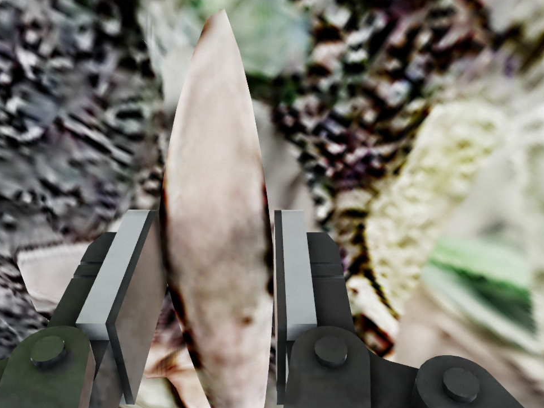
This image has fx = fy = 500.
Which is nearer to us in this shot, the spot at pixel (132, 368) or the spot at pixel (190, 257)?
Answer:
The spot at pixel (132, 368), I think.
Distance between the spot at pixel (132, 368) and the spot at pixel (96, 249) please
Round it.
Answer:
Best guess: 3 centimetres.
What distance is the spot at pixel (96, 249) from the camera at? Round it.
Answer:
11 centimetres from the camera.
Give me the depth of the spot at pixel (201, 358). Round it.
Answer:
About 13 centimetres.
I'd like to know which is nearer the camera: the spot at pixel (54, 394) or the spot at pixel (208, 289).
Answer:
Looks like the spot at pixel (54, 394).
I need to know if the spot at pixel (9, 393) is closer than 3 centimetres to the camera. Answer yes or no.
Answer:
no
